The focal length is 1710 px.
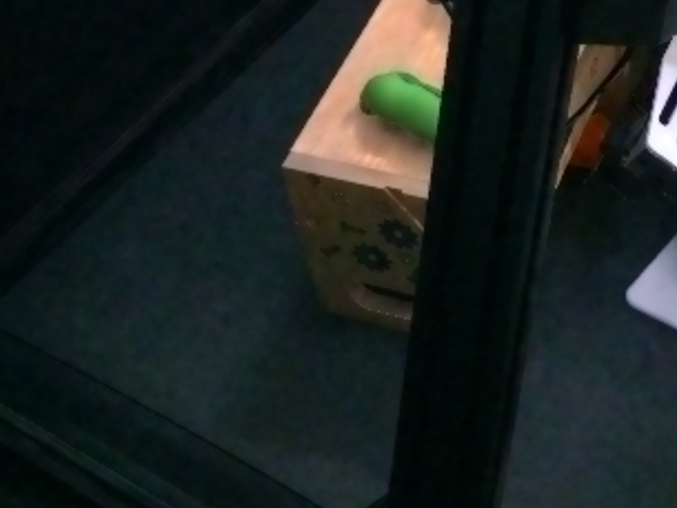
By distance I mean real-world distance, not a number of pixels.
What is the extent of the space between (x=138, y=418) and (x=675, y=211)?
34.1cm

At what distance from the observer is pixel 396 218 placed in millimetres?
908

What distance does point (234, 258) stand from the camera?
1.050 metres

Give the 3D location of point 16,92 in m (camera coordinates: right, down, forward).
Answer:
(-0.192, -0.097, 1.033)

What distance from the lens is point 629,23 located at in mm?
544

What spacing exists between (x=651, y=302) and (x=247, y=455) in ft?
0.803

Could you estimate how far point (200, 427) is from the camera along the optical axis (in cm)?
96.7

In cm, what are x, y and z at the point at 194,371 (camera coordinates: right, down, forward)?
(-8.3, 6.8, 99.6)

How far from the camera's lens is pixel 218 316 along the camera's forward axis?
3.350 feet

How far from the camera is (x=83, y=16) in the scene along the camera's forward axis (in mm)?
1053

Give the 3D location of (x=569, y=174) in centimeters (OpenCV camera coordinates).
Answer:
(14.3, -5.0, 105.3)

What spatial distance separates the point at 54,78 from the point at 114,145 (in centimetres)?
6.9

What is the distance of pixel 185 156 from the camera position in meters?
1.115

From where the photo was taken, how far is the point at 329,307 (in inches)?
39.51

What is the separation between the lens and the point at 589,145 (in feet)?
3.388

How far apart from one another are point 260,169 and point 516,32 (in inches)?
21.66
